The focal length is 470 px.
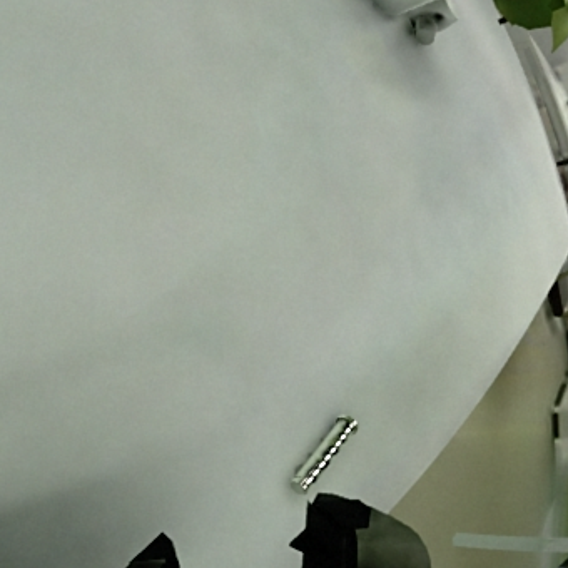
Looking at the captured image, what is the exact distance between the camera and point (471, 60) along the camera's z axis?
31.80 inches

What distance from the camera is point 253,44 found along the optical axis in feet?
0.996

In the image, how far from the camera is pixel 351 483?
0.309 meters

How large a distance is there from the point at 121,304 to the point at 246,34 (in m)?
0.216

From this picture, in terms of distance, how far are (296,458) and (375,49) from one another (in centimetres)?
40.8

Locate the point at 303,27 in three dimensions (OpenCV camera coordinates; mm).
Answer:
(22, -214, 359)

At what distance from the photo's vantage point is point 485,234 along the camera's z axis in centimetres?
60.5

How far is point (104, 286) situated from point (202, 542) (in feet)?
0.452

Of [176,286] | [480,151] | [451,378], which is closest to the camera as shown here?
[176,286]

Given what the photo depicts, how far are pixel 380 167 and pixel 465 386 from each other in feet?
0.811

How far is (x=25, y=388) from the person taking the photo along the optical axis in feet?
0.538

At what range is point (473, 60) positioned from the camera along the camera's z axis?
820 mm

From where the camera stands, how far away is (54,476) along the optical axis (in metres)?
0.166

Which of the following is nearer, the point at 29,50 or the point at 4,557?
the point at 4,557

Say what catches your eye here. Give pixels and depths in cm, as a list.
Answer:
- silver metal pin [344,425]: 29.1 cm

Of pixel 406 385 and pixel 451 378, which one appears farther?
pixel 451 378

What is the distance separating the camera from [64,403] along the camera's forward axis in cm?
17.5

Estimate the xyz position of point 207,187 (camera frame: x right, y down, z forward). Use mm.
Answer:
(-41, -52, 251)
